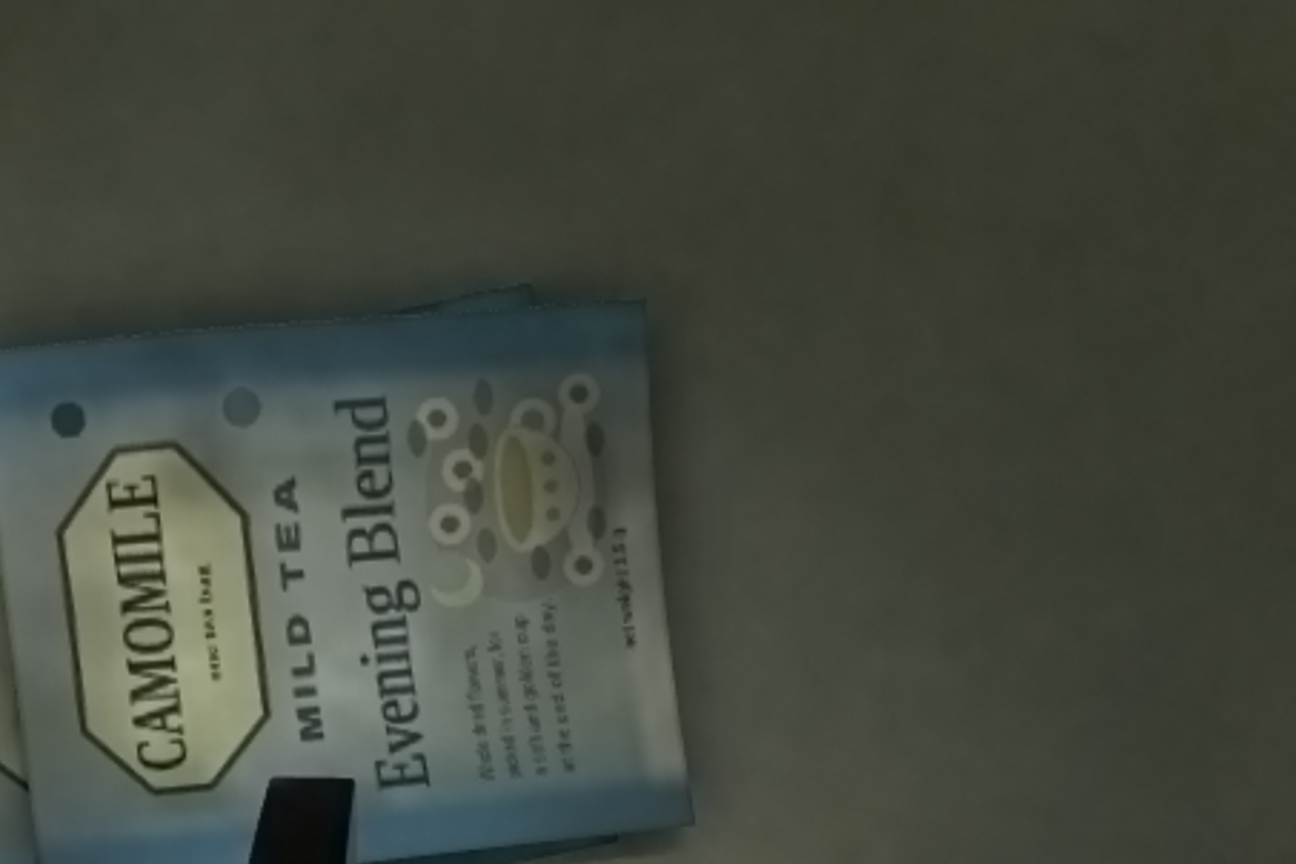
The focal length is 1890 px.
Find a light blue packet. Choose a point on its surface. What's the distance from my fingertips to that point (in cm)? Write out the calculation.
Where the fingertips would meet: pixel (849, 832), depth ≈ 16.7 cm
Light blue packet: pixel (502, 693), depth ≈ 22.0 cm
Ahead = object depth - fingertip depth = 22.0 - 16.7 = 5.3 cm
Right of the fingertips ≈ -2.9 cm
Down from the fingertips ≈ -0.7 cm
Distance = √(ahead² + right² + down²) = √(5.3² + (-2.9)² + (-0.7)²) = 6.1 cm
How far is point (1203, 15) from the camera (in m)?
0.204
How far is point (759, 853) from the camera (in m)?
0.232
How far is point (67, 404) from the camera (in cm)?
21.4
